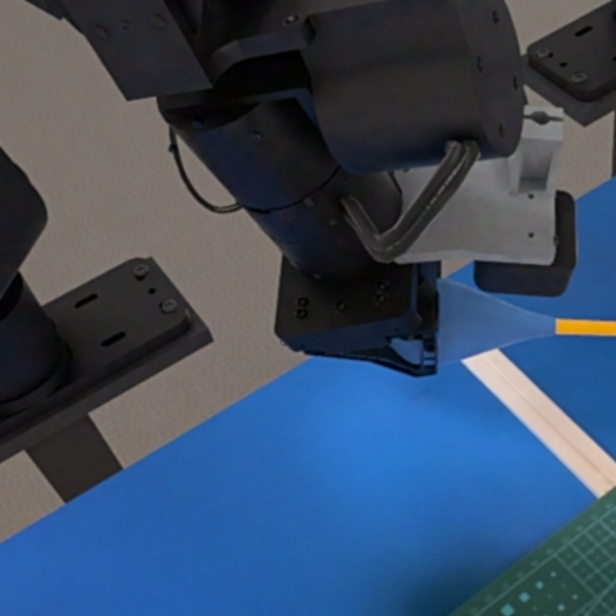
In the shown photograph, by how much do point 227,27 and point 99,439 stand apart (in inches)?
14.01

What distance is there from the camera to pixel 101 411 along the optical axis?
156.6 centimetres

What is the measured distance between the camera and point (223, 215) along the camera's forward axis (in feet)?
5.947

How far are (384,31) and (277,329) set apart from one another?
15.6 centimetres

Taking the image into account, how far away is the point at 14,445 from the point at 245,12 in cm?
32.3

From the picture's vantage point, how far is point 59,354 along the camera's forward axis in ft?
1.955

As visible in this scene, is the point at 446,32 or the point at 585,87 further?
the point at 585,87

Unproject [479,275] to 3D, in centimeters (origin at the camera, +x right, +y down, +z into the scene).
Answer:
(7.3, -1.4, 43.0)

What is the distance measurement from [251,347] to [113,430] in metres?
0.241

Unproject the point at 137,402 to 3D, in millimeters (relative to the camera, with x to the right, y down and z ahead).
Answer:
(-254, 145, 1563)

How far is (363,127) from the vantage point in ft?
1.154

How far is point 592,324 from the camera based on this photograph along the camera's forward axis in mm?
518

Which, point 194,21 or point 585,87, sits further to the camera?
point 585,87

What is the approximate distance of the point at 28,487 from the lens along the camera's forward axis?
149.7cm

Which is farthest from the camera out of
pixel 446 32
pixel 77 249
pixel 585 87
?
pixel 77 249

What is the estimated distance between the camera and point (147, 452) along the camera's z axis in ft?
4.905

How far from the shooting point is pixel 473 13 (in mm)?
331
